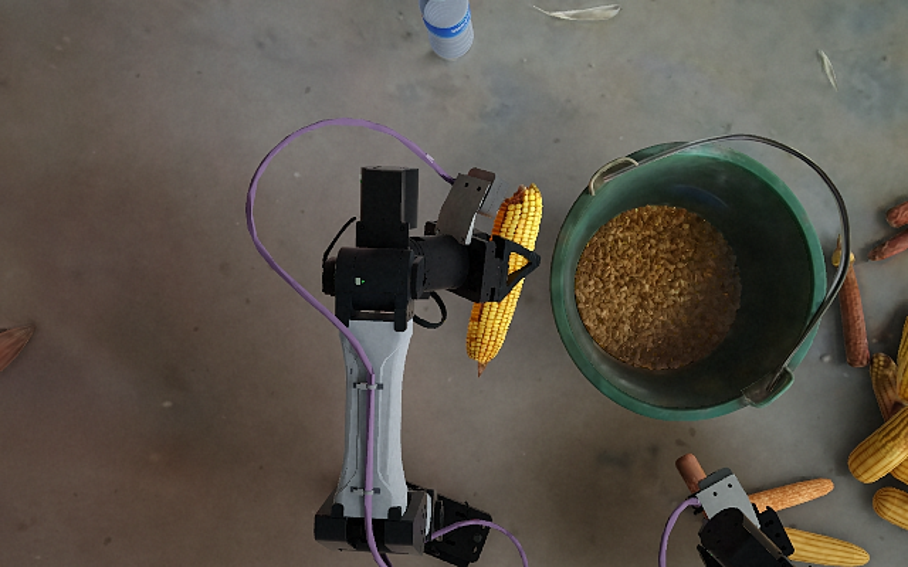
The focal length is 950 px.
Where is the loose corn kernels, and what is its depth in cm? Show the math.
Pixel: (666, 268)
Edge pixels: (574, 287), (742, 287)
Size in pixels = 742 - 574 = 168 px
Real size ≈ 22.9 cm
Depth = focal length · real size / size in pixels = 950 · 22.9 / 168 = 129.5 cm
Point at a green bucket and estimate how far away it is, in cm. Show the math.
Pixel: (779, 255)
Edge pixels: (570, 208), (816, 331)
Size in pixels = √((816 - 570)² + (331 - 208)²) = 275 px
Real size ≈ 31.0 cm
Depth = focal length · real size / size in pixels = 950 · 31.0 / 275 = 107.1 cm
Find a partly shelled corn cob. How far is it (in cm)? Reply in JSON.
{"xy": [487, 312], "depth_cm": 102.1}
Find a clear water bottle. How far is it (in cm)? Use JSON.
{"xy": [441, 26], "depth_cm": 121.1}
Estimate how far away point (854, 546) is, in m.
1.270
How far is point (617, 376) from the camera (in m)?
1.169
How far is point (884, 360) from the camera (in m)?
1.272
